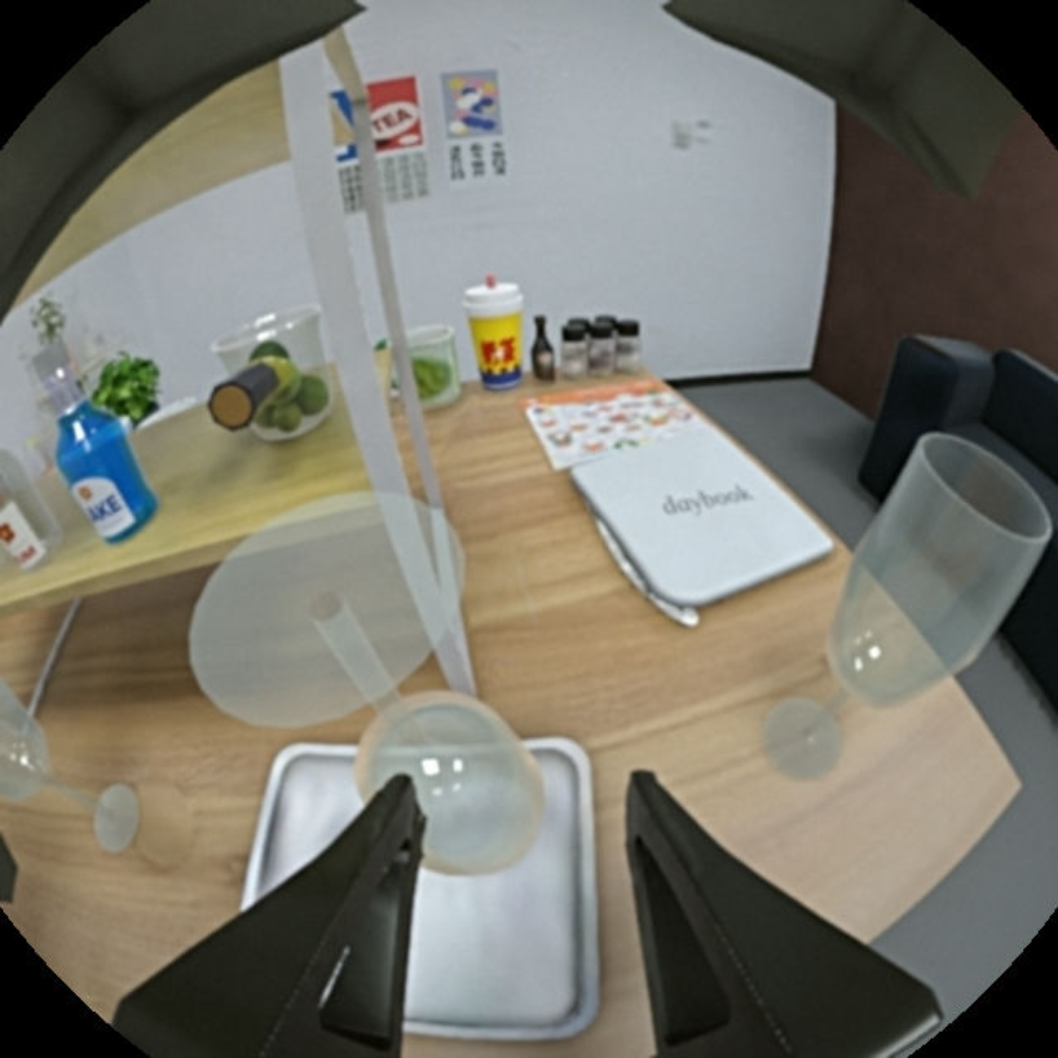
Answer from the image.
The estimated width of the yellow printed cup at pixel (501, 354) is 6.8cm.
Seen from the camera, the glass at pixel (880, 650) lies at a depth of 13.0cm.
